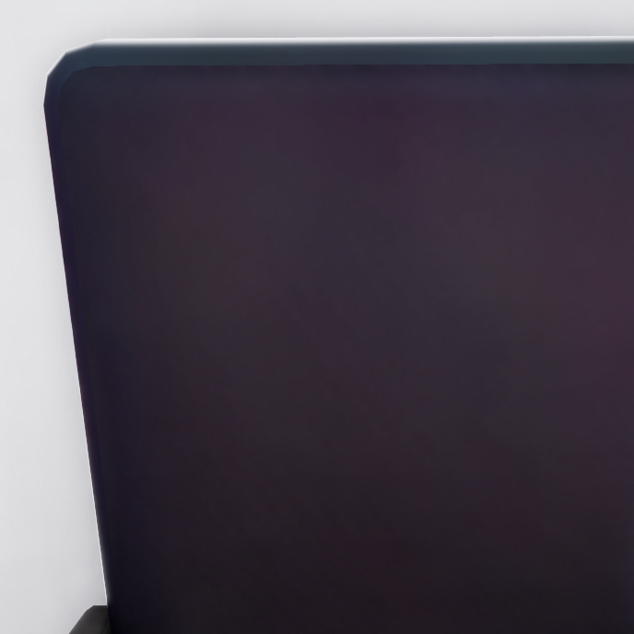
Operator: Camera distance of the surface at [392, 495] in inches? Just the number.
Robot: 3.5
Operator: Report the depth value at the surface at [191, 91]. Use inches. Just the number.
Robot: 2.9
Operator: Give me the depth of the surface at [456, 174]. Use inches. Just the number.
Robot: 3.0
